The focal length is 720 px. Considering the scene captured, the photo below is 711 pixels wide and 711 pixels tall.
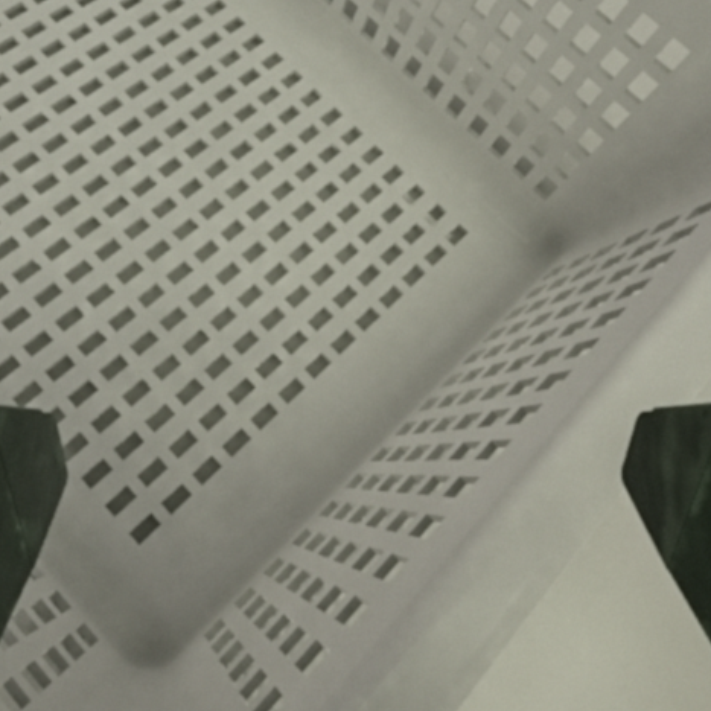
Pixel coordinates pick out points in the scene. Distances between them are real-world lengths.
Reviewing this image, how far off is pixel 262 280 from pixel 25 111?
0.355 feet

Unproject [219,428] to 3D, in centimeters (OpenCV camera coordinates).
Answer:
(-4.4, 2.3, 23.5)

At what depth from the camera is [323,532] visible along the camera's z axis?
0.203 m

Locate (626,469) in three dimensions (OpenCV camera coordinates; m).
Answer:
(0.035, 0.015, 0.099)

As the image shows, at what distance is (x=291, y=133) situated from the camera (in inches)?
10.67

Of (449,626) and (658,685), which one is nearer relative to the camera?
(449,626)

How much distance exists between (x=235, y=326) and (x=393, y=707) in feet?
0.479

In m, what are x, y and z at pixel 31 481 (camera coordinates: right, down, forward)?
(-0.038, 0.015, 0.084)

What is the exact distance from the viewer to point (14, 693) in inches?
5.74

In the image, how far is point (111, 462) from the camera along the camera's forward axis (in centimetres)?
22.5

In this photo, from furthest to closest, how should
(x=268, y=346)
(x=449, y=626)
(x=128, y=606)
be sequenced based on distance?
(x=268, y=346)
(x=128, y=606)
(x=449, y=626)

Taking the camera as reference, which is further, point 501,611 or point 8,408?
point 501,611

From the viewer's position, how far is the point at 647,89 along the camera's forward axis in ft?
1.054

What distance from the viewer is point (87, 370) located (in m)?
0.231

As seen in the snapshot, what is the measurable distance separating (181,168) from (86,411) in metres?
0.094

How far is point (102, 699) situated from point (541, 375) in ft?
0.420

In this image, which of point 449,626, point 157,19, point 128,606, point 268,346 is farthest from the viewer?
point 157,19

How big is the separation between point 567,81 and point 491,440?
131 mm

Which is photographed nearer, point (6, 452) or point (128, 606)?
point (6, 452)

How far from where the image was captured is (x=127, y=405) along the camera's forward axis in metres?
0.231

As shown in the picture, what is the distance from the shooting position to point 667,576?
0.853ft

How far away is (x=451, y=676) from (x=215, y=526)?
0.115 metres

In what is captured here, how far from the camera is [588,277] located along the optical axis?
0.219 metres
